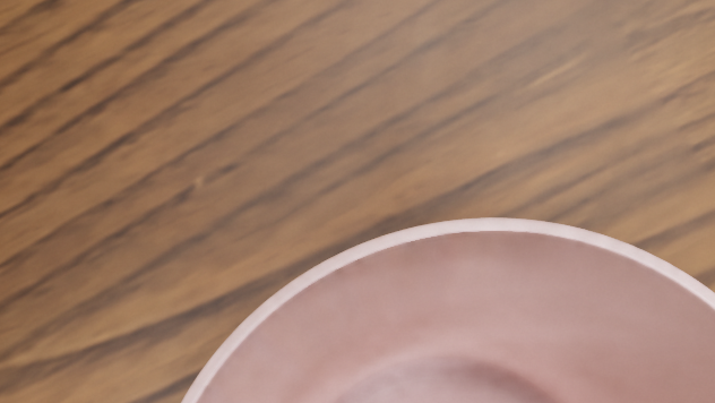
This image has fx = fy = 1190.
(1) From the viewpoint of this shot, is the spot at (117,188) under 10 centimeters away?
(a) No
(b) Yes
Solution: a
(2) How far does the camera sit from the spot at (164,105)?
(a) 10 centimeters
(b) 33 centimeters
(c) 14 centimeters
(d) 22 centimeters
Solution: d
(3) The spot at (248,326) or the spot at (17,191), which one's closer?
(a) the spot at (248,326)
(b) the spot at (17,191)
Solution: a
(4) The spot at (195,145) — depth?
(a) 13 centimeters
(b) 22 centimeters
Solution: b
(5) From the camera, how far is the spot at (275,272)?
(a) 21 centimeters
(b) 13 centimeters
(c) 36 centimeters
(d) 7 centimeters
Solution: a
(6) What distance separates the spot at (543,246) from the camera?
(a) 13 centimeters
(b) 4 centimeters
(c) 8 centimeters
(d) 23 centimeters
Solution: a
